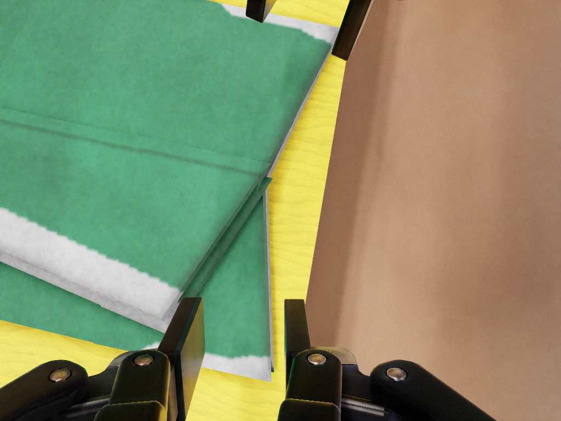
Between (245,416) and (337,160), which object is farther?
(337,160)

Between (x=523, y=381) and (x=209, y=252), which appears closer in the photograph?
(x=209, y=252)

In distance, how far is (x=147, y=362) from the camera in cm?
11.2

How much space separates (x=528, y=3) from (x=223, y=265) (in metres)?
0.26

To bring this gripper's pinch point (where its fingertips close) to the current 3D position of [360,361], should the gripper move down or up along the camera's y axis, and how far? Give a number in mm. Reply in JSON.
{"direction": "down", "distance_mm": 49}

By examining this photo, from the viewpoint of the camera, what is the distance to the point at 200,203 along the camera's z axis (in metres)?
0.19

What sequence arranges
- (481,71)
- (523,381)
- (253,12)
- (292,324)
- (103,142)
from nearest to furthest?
(292,324)
(253,12)
(103,142)
(523,381)
(481,71)

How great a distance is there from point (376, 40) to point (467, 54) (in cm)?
5.8

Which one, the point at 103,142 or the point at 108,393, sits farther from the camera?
the point at 103,142

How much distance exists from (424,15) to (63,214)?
247mm

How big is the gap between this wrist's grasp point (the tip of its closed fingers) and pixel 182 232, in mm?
51

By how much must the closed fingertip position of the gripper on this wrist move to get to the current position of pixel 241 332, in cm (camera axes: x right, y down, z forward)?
(-0.4, 1.1, 3.3)

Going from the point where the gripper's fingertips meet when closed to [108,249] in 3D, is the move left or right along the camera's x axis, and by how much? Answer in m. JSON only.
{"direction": "left", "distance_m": 0.057}

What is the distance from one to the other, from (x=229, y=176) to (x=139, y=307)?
64mm

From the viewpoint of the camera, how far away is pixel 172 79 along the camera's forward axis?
0.21 m

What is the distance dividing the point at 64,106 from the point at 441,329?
232 mm

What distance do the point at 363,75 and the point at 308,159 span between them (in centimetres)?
10.9

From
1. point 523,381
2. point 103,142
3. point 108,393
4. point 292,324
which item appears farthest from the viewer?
point 523,381

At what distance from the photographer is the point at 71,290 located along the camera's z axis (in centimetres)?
19.2

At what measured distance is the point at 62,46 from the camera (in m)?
0.21

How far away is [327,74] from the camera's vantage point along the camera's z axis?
0.22m

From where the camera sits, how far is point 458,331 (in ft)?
0.90

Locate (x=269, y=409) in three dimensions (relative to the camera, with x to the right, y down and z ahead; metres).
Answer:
(-0.005, 0.085, 0.199)

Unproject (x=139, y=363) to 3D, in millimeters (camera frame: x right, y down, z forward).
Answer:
(-34, 36, 111)

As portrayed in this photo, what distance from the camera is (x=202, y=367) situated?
0.639 feet

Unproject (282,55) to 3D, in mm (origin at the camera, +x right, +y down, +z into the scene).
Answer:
(1, -70, 210)

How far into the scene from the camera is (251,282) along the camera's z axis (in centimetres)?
19.7
